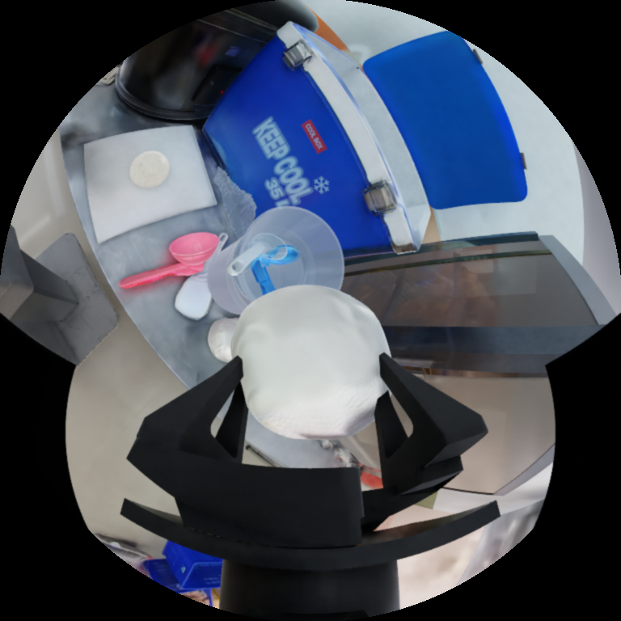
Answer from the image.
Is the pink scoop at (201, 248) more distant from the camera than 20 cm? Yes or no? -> Yes
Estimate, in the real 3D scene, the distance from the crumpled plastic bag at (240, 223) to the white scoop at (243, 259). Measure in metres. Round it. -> About 0.25 m, straight-line.
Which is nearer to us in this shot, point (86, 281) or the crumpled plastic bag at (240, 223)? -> The crumpled plastic bag at (240, 223) is closer.
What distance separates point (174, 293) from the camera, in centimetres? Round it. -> 36 cm from the camera.
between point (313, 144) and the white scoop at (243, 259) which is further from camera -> Point (313, 144) is farther.
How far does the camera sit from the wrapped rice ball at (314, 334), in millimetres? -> Roughly 97 mm.
